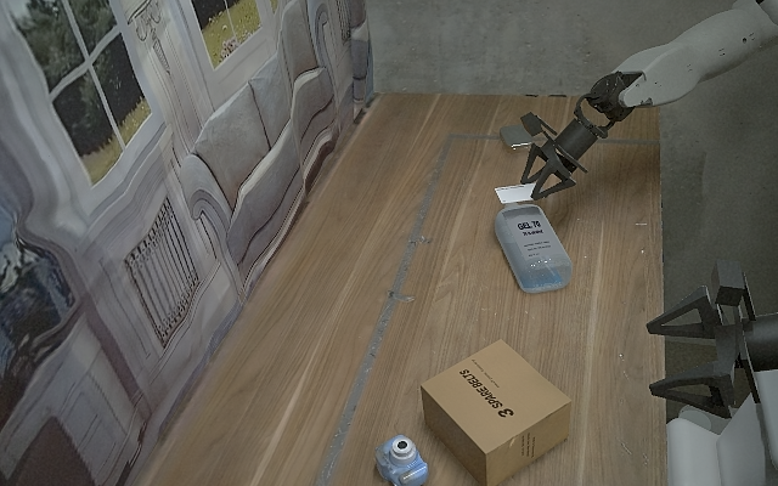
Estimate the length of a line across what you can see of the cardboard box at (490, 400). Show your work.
True size ≈ 16.8 cm
Opposite edges: (462, 360), (532, 460)
Apparent size = √((532 − 462)² + (460 − 360)²) = 122 px
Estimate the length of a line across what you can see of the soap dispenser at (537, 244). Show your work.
True size ≈ 9.8 cm
Opposite edges: (507, 259), (557, 236)
Apparent size = √((557 − 507)² + (259 − 236)²) = 55 px
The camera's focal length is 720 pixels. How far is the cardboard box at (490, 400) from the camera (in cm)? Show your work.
Depth = focal length × true size / apparent size = 720 × 16.8 / 122 = 99.1 cm
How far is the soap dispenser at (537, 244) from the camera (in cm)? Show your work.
Depth = focal length × true size / apparent size = 720 × 9.8 / 55 = 128.3 cm
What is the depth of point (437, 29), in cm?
186.4
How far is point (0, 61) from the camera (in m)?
0.729
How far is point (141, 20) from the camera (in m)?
0.980
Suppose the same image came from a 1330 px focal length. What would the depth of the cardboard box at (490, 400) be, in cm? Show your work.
Depth = focal length × true size / apparent size = 1330 × 16.8 / 122 = 183.1 cm
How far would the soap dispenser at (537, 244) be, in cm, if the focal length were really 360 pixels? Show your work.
Depth = focal length × true size / apparent size = 360 × 9.8 / 55 = 64.1 cm
